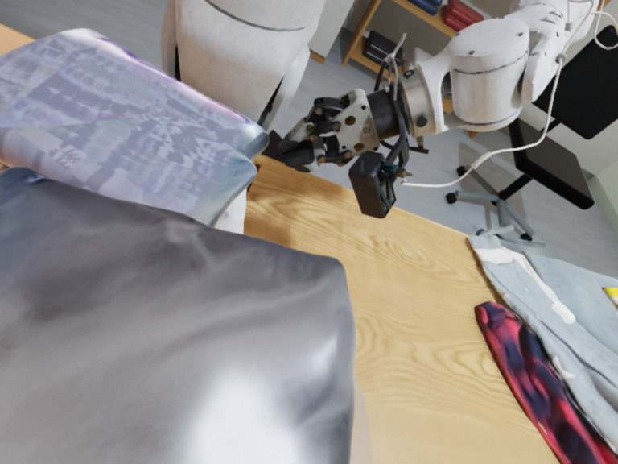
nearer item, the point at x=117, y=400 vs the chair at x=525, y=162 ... point at x=117, y=400
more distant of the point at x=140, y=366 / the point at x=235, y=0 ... point at x=235, y=0
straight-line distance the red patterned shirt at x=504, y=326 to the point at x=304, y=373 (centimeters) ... 49.3
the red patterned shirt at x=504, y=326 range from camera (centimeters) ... 59.4
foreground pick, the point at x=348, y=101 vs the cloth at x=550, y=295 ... point at x=348, y=101
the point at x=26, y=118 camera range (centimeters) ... 34.5
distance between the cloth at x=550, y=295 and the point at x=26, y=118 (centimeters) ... 83.4
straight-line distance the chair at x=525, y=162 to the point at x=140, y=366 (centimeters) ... 199.7
